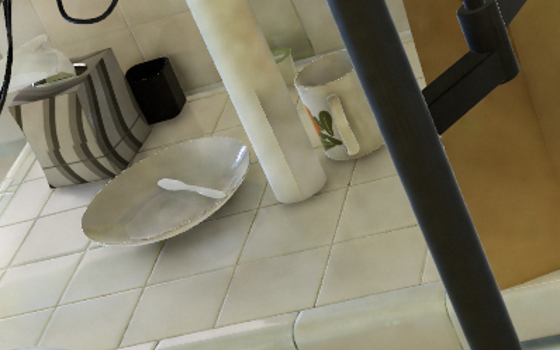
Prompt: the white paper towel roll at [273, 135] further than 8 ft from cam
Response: no

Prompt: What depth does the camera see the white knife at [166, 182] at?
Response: 6 ft

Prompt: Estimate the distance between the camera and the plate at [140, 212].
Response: 6 ft

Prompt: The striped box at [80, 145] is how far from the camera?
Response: 7 ft

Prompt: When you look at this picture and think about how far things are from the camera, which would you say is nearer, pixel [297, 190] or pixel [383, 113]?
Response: pixel [383, 113]

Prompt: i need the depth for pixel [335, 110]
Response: 6 ft

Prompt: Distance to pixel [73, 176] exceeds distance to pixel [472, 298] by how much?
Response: 4 ft

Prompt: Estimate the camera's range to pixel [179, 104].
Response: 7 ft

